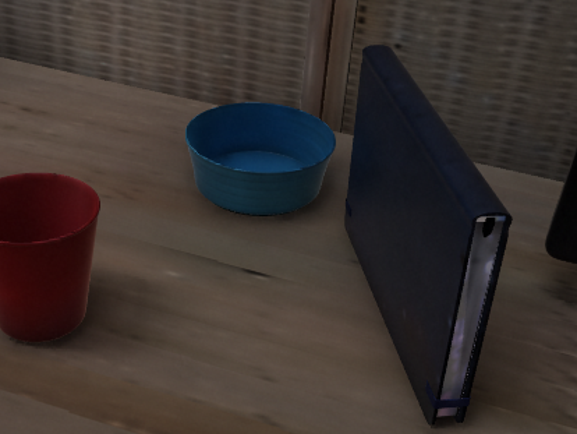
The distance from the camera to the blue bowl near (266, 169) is 0.74 metres.
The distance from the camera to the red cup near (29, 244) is 0.49 metres.
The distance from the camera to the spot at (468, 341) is 0.48 metres.
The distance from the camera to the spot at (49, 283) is 0.51 metres.
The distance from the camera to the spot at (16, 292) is 0.51 metres.
